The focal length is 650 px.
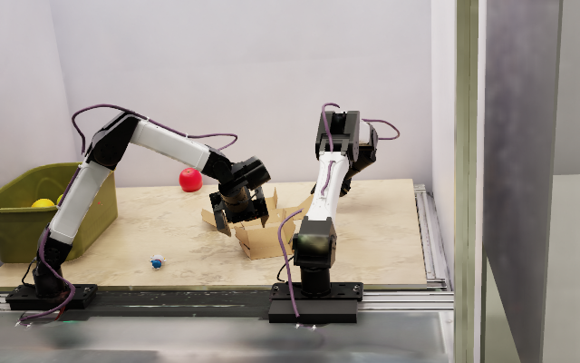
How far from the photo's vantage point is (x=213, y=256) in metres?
1.669

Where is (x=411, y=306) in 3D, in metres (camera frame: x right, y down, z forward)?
(0.255, 0.261, 1.354)

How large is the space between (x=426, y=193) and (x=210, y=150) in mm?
887

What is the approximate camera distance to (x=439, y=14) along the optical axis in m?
1.637

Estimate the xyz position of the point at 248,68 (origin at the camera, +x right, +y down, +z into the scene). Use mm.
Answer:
(-131, -359, 2057)

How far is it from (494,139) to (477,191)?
468 millimetres

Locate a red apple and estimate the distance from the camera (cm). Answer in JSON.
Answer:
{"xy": [192, 184], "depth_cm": 212.4}

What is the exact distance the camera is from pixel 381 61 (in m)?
1.993

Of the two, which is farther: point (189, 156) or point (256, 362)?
point (189, 156)

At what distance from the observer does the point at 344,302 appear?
4.397 ft

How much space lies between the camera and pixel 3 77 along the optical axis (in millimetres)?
1822

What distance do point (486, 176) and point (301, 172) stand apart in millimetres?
690

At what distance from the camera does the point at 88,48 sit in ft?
6.916

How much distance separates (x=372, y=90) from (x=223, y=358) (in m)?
1.085

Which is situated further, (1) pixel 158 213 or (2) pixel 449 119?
(1) pixel 158 213

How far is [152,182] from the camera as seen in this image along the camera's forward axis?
223.5 centimetres

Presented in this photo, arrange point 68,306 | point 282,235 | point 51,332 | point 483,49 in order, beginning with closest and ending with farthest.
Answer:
point 483,49
point 51,332
point 68,306
point 282,235

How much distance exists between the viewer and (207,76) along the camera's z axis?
2085mm
